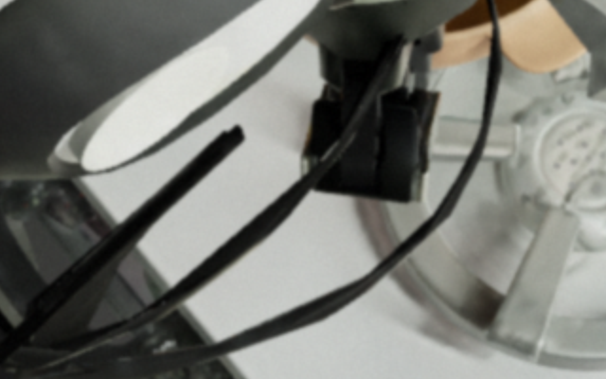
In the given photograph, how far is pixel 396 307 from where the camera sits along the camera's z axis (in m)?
1.093

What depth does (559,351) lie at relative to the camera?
107.6 centimetres

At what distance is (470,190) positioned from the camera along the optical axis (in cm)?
110.7

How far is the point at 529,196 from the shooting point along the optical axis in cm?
109.8

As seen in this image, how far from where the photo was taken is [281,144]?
111.2 centimetres

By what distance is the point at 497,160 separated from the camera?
1.088 m

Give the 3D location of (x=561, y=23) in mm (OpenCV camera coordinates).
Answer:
(73, -47, 1000)

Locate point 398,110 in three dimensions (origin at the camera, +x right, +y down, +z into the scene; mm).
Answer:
(25, -20, 917)

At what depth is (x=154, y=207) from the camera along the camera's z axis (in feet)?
2.784

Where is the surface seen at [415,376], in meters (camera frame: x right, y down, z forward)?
(0.035, 0.057, 1.086)

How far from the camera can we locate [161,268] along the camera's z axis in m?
1.099

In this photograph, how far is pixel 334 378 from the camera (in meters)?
1.086

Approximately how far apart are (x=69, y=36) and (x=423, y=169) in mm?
235
